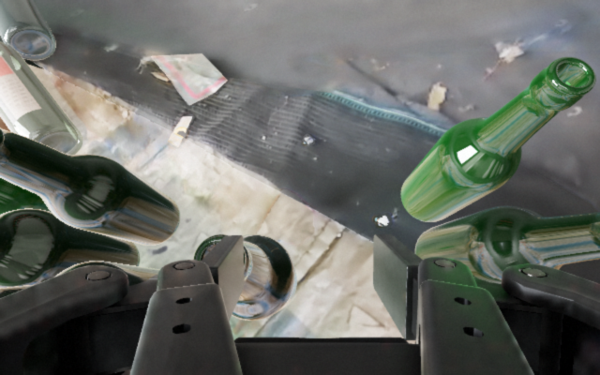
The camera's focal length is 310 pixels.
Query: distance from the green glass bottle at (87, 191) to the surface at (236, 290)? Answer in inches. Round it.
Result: 9 in.
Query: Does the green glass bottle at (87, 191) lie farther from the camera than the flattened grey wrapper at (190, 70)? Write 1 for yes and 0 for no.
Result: 0
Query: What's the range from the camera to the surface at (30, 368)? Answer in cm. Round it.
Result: 6 cm.
